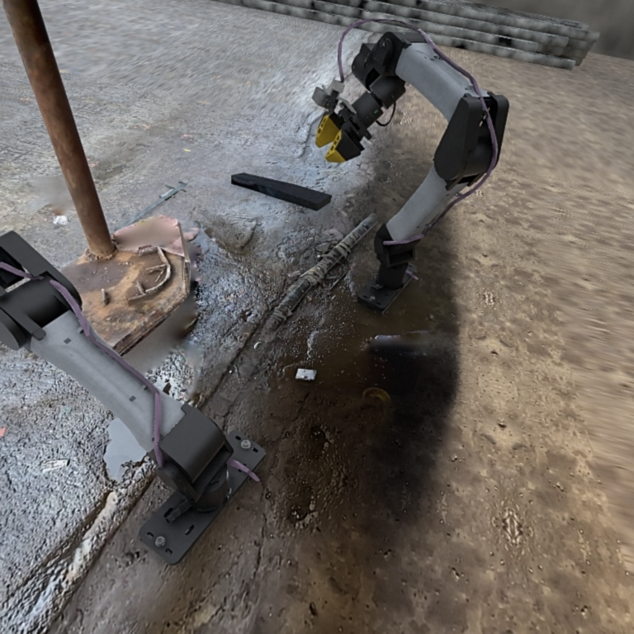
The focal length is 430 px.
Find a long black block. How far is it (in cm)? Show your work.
Position in the image: (259, 184)
Edges: (231, 175), (327, 204)
Span in pixels = sqrt((327 - 231)**2 + (204 - 175)**2) = 100 px
Physical span ~ 30.4 cm
Distance from the camera = focal length * physical span / span in pixels = 430 * 30.4 / 100 = 130.7 cm
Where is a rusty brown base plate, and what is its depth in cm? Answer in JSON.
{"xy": [129, 259], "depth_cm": 86.8}
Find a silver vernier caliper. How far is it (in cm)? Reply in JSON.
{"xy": [173, 191], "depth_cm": 122.4}
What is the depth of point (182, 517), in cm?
59.8
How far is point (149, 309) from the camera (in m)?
0.761
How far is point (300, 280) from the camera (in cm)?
100.8
